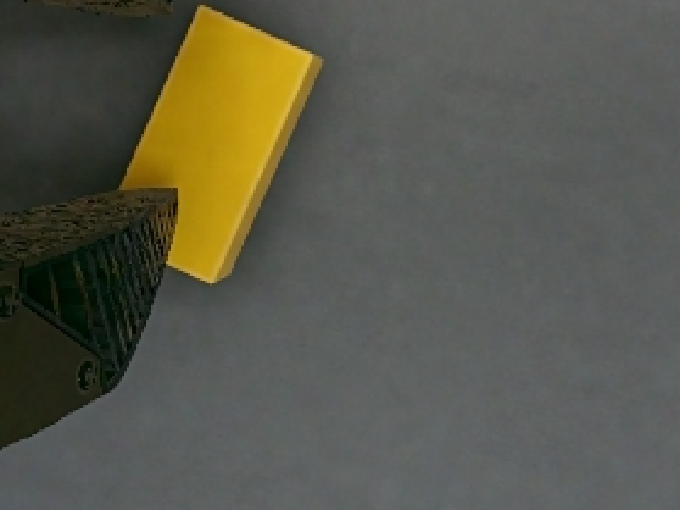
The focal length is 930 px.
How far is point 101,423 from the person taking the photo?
0.803 ft

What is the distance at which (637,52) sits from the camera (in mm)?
211

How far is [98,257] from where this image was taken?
0.157 metres

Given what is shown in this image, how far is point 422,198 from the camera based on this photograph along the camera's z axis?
224 mm

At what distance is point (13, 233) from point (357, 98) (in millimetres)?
92

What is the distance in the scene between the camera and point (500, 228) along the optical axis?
0.222m

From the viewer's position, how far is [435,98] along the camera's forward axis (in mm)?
221

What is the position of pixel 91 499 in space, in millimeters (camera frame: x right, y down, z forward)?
(-59, 58, 248)

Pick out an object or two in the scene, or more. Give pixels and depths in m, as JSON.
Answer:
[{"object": "golden yellow block", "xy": [254, 91], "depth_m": 0.213}]

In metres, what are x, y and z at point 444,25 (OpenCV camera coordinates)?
(0.025, -0.055, 0.218)

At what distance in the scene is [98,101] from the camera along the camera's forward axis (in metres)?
0.234

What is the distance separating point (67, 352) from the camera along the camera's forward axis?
0.149 m
